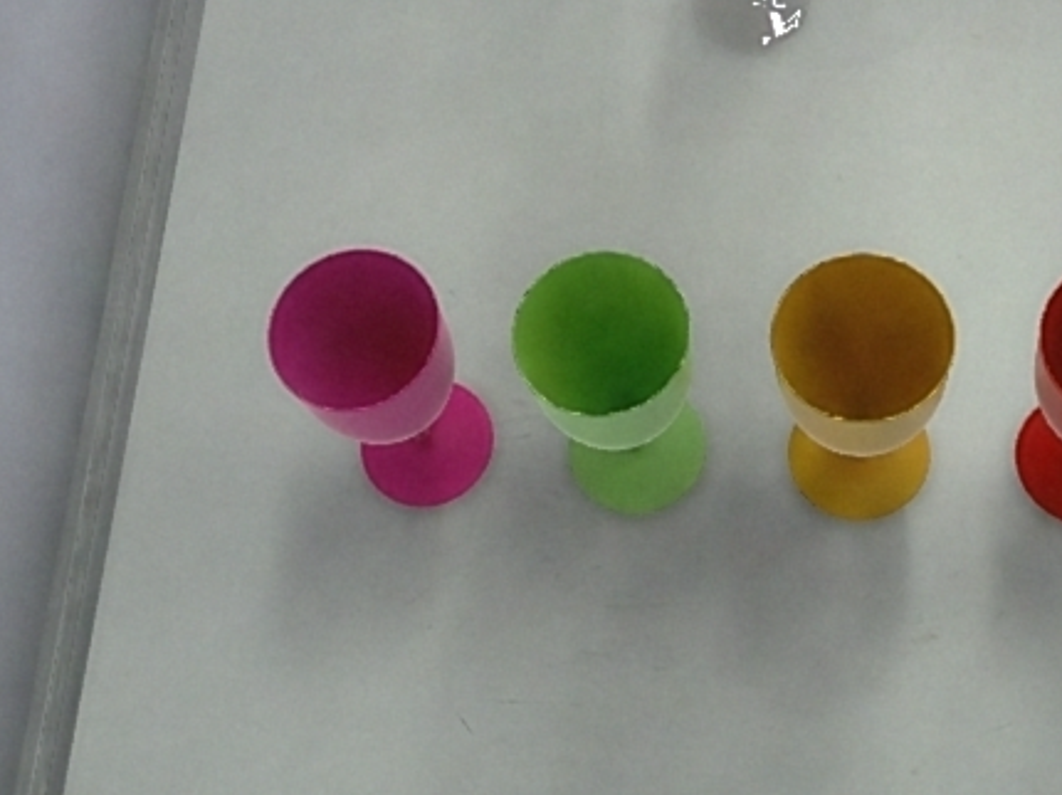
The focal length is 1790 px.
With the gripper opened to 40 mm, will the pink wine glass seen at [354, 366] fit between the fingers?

No.

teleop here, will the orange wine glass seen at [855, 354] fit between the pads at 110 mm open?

Yes.

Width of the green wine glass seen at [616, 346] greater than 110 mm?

No.

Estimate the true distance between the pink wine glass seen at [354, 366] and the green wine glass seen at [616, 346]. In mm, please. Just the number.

137

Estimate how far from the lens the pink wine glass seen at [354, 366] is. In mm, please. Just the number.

929

